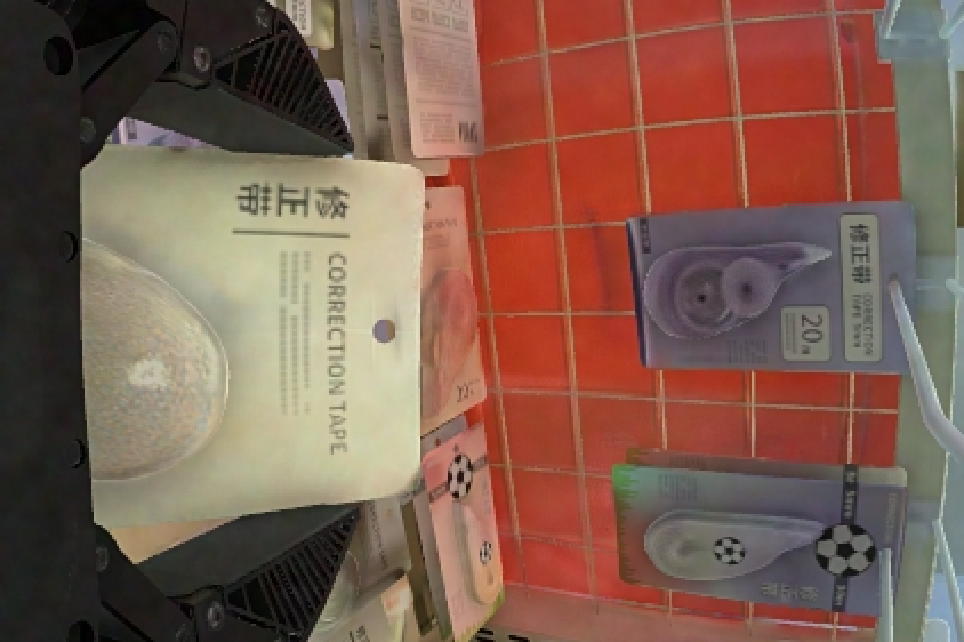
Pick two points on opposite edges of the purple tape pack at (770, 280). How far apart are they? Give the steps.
Real size ≈ 8.6 cm
Opposite edges: (770, 206), (770, 371)
Size in pixels = 371 - 206 = 165 px
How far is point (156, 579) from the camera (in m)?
0.12
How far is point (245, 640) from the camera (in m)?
0.12
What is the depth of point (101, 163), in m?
0.14
